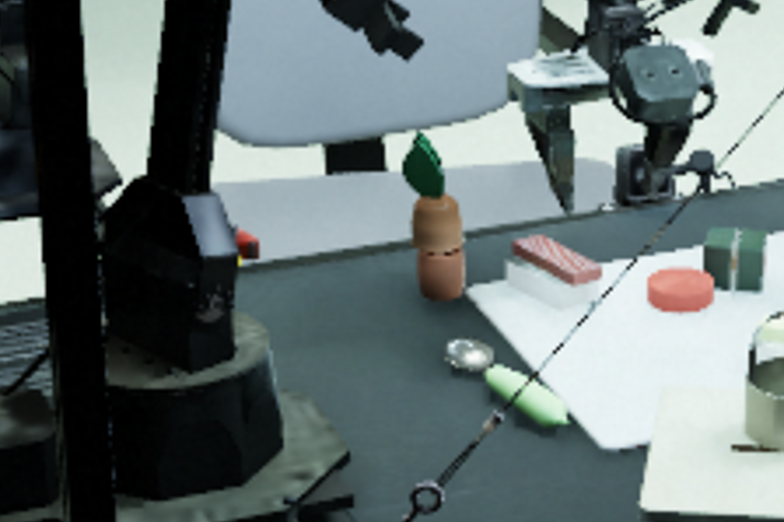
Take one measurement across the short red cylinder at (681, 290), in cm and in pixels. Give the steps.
True size ≈ 4.9 cm
Edges: (647, 290), (714, 290)
Size in the image = 714 - 647 = 67 px
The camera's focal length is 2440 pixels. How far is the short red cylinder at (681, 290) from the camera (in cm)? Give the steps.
Distance from the camera = focal length * true size / size in the image = 2440 * 4.9 / 67 = 178.4 cm
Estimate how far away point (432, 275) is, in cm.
182.1
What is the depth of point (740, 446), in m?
1.410
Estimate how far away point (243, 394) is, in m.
1.502
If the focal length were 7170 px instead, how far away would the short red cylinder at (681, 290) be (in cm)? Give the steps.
Distance from the camera = focal length * true size / size in the image = 7170 * 4.9 / 67 = 524.4 cm
